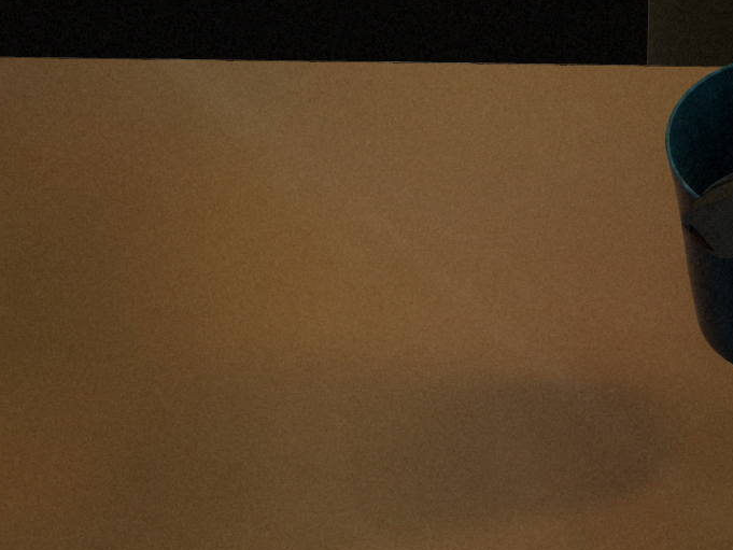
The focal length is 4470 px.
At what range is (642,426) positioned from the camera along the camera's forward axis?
1.519m

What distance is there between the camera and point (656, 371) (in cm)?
153.5

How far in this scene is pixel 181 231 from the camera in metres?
1.588

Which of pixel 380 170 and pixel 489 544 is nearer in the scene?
pixel 489 544

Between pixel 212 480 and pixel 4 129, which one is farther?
pixel 4 129

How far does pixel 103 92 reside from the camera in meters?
1.637

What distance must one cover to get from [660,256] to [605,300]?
0.094ft

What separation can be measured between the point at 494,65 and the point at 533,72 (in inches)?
0.58

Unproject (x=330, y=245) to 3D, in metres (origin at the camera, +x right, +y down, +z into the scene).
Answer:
(-0.013, -0.010, 1.580)

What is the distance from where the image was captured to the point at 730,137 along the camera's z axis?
145.5 centimetres

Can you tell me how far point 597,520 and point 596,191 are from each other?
152 mm

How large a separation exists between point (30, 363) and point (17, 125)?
0.116 metres

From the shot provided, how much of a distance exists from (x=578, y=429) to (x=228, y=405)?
12.0 centimetres

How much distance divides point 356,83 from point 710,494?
232mm

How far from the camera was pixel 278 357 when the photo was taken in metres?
1.545

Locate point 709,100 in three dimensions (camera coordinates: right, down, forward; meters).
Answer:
(0.111, -0.056, 1.441)

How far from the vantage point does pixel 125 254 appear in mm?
1581

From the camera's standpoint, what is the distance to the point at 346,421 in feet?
5.002

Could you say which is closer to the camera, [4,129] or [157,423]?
[157,423]

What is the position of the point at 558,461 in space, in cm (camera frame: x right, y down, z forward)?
(6.5, 6.3, 150.9)

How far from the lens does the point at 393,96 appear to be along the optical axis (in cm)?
163.0
